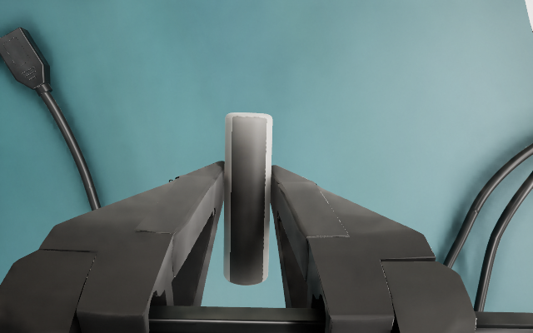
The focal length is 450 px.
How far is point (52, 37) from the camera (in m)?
0.246
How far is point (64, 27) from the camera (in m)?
0.246
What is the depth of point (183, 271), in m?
0.129
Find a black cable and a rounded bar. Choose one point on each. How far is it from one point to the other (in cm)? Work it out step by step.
Black cable: at (484, 271), depth ≈ 25.5 cm
Rounded bar: at (243, 194), depth ≈ 14.9 cm
Difference in the image plane ≈ 14.0 cm
Depth difference = 25.5 - 14.9 = 10.6 cm
Total distance = √(difference in the image plane² + depth difference²) = √(14.0² + 10.6²) = 17.6 cm
